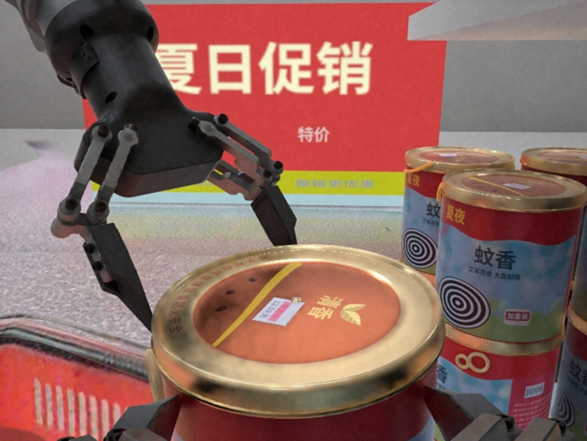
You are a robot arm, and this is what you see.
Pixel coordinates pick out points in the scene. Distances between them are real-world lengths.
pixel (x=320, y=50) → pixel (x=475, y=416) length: 2035 millimetres
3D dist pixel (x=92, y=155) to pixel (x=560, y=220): 400 millimetres
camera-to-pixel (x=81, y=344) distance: 538 millimetres
